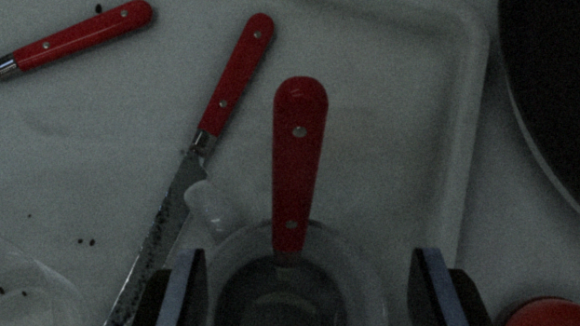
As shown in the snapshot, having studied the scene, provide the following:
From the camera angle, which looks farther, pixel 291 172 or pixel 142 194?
pixel 142 194

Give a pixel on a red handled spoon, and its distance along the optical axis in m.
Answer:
(307, 108), 0.183 m

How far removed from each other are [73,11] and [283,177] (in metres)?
0.234

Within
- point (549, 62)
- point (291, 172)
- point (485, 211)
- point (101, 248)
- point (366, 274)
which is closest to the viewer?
point (291, 172)

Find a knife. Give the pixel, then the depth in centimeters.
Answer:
[248, 44], 35.7 centimeters

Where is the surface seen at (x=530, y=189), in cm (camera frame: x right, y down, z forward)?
(14.8, 1.6, 35.9)

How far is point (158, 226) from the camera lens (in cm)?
32.8

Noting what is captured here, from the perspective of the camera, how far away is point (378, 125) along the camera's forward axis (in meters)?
0.359

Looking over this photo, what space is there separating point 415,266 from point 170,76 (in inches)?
9.69

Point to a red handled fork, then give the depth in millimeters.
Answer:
[108, 20], 356 millimeters

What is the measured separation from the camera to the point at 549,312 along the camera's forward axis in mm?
303

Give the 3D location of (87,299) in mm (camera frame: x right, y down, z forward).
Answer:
(-111, 75, 319)

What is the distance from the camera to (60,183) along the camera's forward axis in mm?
337

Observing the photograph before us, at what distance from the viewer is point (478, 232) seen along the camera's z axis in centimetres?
34.9

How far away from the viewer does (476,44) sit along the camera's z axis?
13.74 inches

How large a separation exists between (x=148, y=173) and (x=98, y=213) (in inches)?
1.42

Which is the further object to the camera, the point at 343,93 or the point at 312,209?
the point at 343,93

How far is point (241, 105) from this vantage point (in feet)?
1.172

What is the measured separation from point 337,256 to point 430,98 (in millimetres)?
143

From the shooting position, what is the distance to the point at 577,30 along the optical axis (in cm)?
38.7
